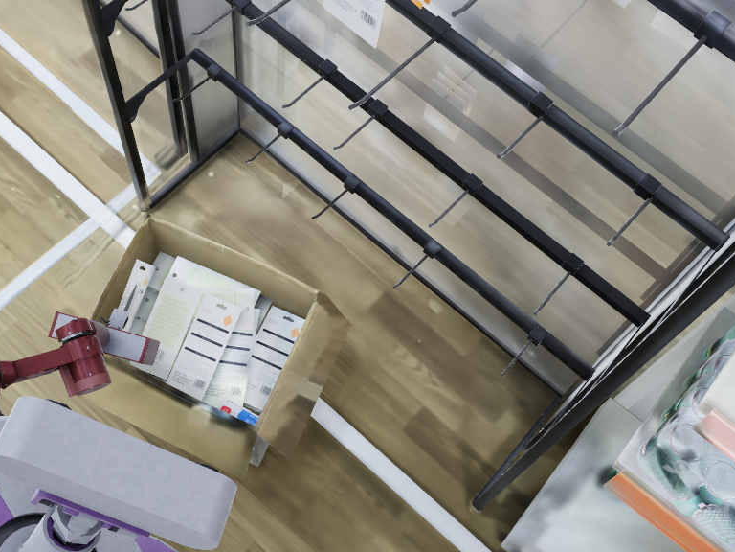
What's the camera's distance to the spot at pixel (83, 379) in metres? Answer in JSON. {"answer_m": 1.37}
How much larger is the depth of the scissors packet seen at (215, 280) than that of the spot at pixel (57, 363) in metres? Answer in JSON. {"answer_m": 0.59}
What's the z-distance of the brown cardboard box seen at (290, 412) from the camera in metres? Answer in JSON. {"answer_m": 1.79}
Let me know the depth of the white card seen at (138, 291). I need it in metres. Answer in JSON. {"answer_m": 1.93}
Along the viewing direction, how far away is the spot at pixel (56, 541) in metres? Answer in JSON. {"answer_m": 0.68}
In this picture, how far from the camera is the spot at pixel (145, 301) in metres? Answer in JSON. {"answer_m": 1.99}
Say the depth of the spot at pixel (163, 273). I need it in metres. Answer in JSON. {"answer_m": 1.97}
camera to the spot at pixel (723, 462) distance pls
I need it in metres. Answer in JSON. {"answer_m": 1.31}
